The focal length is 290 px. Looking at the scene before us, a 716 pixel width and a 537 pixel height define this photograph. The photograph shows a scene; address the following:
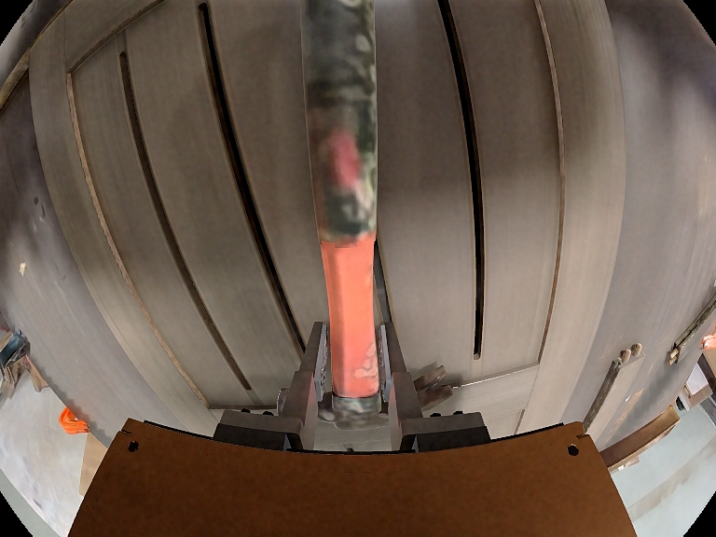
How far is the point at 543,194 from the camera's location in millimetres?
136

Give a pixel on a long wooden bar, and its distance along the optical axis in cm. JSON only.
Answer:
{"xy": [677, 347], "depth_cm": 21.3}

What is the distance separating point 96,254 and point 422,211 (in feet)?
0.723

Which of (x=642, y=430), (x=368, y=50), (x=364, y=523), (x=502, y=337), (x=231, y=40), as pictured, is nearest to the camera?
(x=364, y=523)

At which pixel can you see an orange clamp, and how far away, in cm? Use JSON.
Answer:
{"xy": [76, 427], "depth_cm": 30.4}

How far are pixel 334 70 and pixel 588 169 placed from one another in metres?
0.146

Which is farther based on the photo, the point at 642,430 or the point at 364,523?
the point at 642,430

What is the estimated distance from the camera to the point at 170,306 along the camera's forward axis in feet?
0.562

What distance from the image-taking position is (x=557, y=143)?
0.122 m

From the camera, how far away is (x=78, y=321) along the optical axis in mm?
200

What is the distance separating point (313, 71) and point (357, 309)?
9.6 cm

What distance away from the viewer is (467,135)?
0.443ft

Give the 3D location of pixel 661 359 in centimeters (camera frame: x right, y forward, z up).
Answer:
(42.5, 23.1, -12.7)

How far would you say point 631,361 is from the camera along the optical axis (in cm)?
20.4

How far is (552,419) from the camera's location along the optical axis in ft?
0.759

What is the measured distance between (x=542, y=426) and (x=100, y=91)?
470 mm

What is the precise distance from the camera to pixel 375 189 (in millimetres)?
105

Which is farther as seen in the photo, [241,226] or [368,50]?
[241,226]

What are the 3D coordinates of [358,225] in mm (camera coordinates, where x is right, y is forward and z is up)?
(0, 107, 16)
